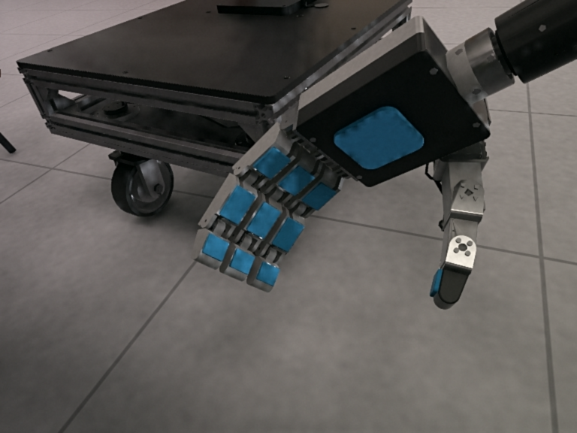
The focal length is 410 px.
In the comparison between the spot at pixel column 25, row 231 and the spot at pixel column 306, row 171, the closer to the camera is the spot at pixel column 306, row 171.
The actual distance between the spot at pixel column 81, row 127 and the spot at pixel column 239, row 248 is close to 488 mm.
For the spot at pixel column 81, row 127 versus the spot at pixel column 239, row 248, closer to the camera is the spot at pixel column 239, row 248.
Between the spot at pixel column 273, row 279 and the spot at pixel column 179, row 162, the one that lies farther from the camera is the spot at pixel column 179, row 162.
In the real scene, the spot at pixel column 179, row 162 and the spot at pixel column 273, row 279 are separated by 306 mm, point to point.
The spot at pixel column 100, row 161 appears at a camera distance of 1148 mm.
